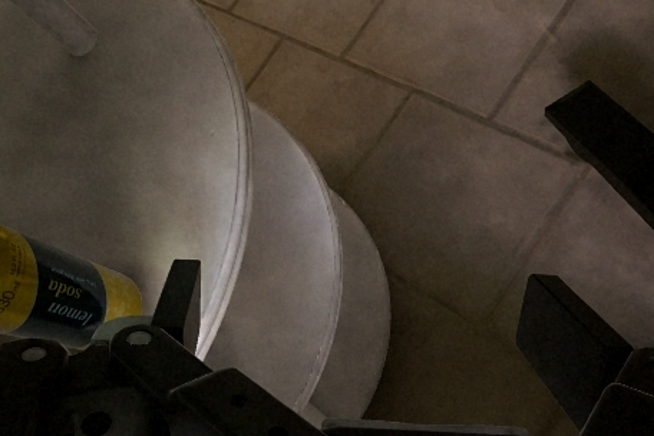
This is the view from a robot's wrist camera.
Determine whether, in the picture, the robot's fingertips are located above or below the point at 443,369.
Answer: Above.
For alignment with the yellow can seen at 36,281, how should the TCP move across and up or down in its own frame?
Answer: 14.8 cm to the left, 6.7 cm down.
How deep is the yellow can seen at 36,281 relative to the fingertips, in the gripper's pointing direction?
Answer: 13.6 cm.
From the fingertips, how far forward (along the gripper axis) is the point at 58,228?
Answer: 29.2 cm.
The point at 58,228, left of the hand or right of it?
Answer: Left.
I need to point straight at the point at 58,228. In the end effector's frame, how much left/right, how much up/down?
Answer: 19.0 cm to the left, 9.5 cm down.
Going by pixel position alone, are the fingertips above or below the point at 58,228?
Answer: Below.
